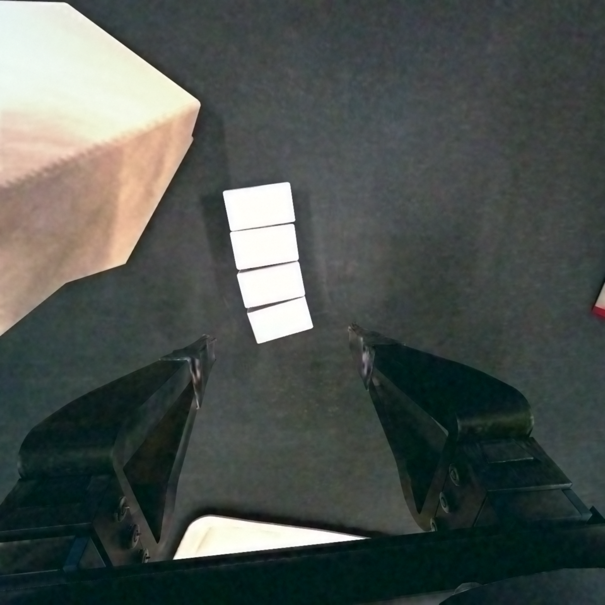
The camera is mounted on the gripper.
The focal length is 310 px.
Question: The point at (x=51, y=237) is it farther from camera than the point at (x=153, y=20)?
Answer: No.

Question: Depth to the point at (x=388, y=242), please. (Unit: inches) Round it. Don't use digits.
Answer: Nine inches.

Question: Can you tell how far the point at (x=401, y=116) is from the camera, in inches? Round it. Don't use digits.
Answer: Eight inches.

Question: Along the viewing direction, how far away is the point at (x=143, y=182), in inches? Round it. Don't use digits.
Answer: Six inches.

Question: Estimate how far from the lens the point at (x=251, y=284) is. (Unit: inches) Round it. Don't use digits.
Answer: Seven inches.

